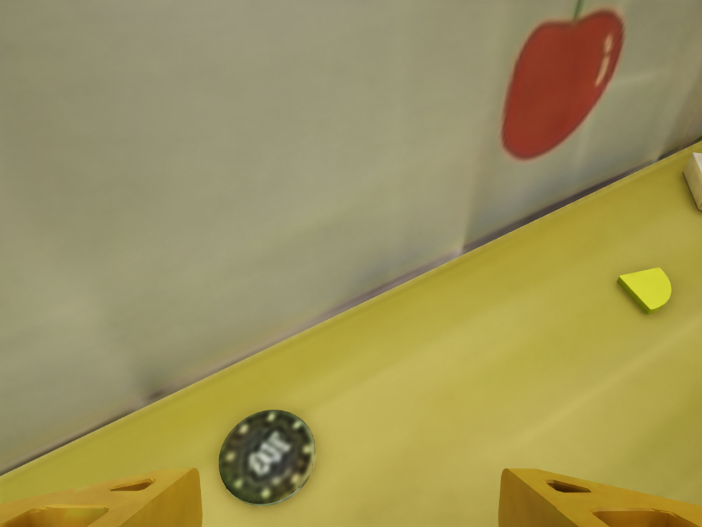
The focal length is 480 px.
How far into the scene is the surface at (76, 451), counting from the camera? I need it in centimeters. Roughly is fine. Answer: 21 centimeters
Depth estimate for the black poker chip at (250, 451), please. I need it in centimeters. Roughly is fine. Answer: 20 centimeters
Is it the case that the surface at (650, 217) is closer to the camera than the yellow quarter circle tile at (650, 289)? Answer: No
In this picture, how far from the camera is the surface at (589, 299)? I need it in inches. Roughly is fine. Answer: 10 inches
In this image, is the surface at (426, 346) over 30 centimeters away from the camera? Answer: No
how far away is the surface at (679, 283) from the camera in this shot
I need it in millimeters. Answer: 266 millimeters
